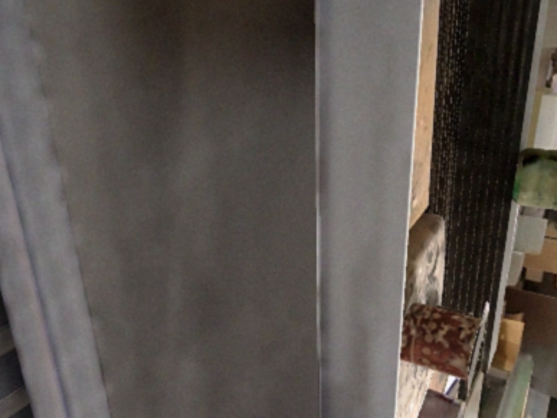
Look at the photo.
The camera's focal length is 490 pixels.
How far back from the lens is the board at 356,301, in millimeters? 78
Tell me whether the point at 121,36 is closer to the camera than the point at 541,192. Reply YES or NO. YES
When you look at this picture and think about how far things are from the camera, which would you say is nearer, the point at 395,22 or the black strip at 492,323? point at 395,22
the point at 241,188 or the point at 372,356 nearer to camera point at 372,356
